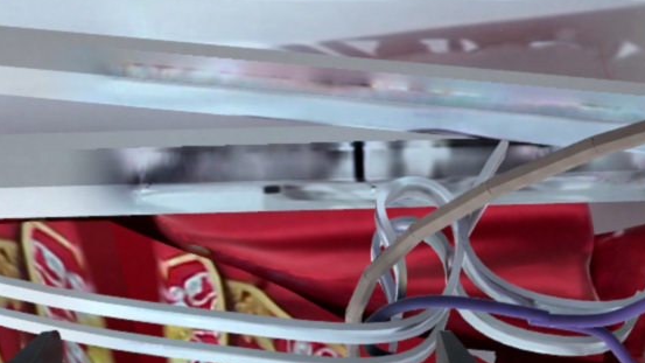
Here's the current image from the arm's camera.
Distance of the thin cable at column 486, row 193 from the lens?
11.2 inches

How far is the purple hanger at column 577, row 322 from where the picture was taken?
12.5 inches

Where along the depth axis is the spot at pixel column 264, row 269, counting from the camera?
28.9 inches

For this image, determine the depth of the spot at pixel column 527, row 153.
15.1 inches

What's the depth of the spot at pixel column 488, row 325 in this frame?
13.7 inches

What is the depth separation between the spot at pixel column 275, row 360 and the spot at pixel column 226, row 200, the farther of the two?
2.1 inches

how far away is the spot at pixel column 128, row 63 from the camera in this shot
13.5 inches

